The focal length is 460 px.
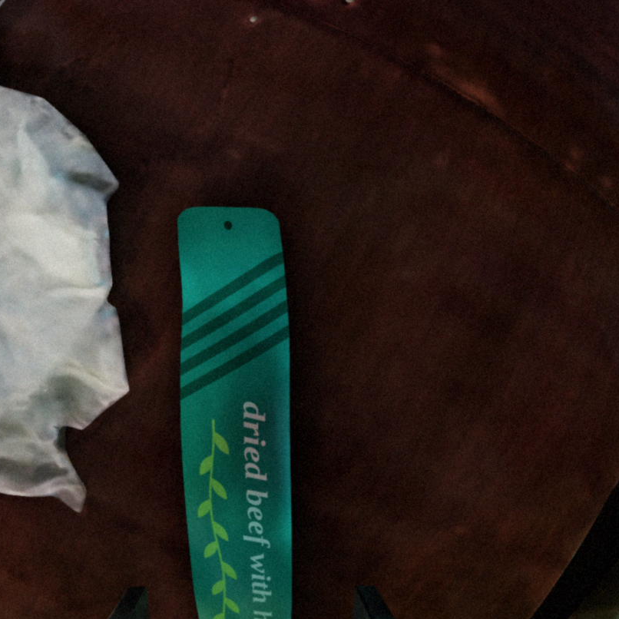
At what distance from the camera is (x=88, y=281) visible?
13.3 centimetres

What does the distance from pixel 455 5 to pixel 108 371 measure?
0.20 m

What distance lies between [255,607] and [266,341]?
97 mm

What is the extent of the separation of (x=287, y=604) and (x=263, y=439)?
0.217ft

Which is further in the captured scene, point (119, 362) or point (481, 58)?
point (481, 58)

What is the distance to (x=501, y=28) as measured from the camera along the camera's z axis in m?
0.16

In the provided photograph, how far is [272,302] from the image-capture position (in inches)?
5.71

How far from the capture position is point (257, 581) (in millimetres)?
141

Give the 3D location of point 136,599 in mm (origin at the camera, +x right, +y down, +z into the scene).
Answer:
(-49, 85, 110)

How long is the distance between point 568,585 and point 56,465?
1.120 feet

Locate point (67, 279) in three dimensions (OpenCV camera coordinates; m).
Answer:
(-0.077, -0.010, 0.134)

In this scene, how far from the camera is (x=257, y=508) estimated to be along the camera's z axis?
0.14 m

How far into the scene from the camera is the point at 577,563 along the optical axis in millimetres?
271

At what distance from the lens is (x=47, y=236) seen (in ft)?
0.44

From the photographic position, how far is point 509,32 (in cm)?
16.5
